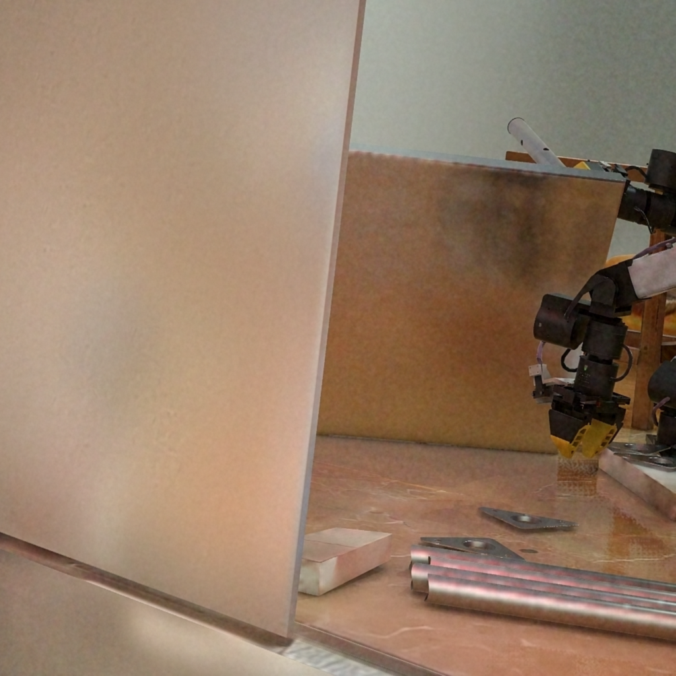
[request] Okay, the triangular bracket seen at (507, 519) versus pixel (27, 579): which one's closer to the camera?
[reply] pixel (27, 579)
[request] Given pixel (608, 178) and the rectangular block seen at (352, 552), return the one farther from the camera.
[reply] pixel (608, 178)
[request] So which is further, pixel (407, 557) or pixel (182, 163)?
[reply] pixel (407, 557)
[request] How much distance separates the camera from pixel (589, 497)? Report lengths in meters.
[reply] 2.37 meters
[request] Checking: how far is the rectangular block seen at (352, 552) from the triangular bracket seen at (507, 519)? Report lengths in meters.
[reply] 0.43 meters
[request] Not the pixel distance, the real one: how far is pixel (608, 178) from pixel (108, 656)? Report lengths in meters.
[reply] 1.20 meters
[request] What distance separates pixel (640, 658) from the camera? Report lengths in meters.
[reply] 1.64 meters
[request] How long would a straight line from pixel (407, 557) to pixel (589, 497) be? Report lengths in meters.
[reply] 0.54 meters
